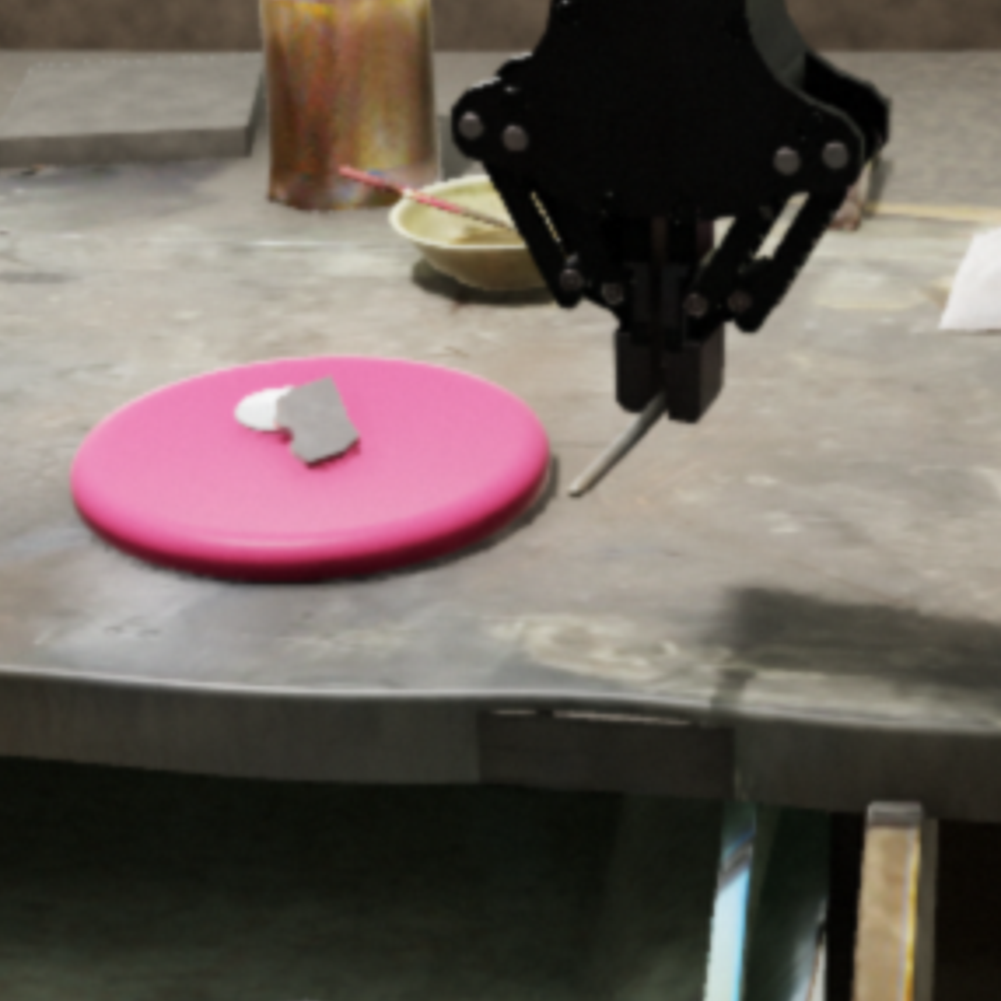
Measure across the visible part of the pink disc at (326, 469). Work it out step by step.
True size ≈ 12.1 cm
Endpoints: (70, 469), (548, 469)
Apparent size = 548 - 70 = 478 px
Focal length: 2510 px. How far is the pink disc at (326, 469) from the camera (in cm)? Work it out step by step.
Distance from the camera = focal length · true size / apparent size = 2510 · 12.1 / 478 = 63.5 cm
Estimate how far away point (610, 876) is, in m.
0.632
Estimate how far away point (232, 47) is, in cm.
105.3
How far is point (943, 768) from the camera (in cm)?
52.2
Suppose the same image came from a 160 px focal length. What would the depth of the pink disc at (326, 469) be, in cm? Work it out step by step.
Distance from the camera = focal length · true size / apparent size = 160 · 12.1 / 478 = 4.1 cm
